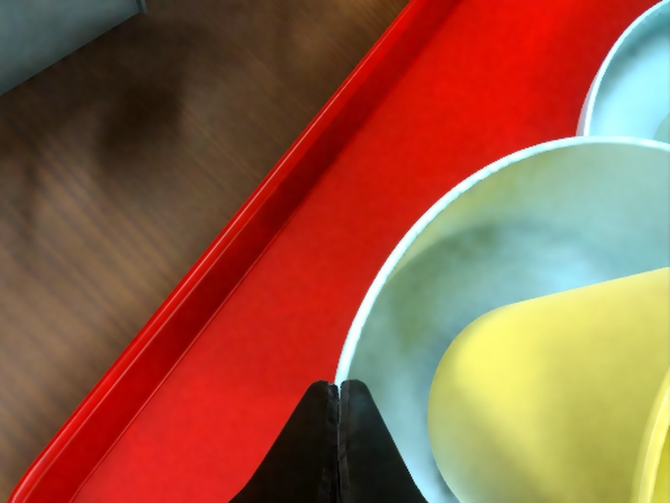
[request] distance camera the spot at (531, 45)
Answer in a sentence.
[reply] In this image, the depth of the spot at (531, 45) is roughly 25.2 centimeters.
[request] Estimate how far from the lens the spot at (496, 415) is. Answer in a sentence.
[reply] Looking through the camera, the spot at (496, 415) is about 9.6 centimeters away.
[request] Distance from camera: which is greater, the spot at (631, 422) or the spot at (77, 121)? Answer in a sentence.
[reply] Of the spot at (631, 422) and the spot at (77, 121), the camera is farther from the spot at (77, 121).
